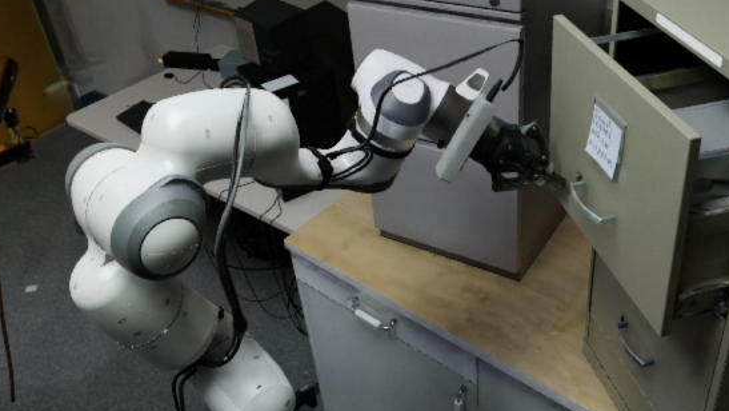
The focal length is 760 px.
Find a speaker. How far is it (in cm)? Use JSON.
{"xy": [261, 43], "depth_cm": 218.8}
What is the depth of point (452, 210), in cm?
168.9
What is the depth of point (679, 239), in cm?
88.3
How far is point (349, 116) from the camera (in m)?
2.431
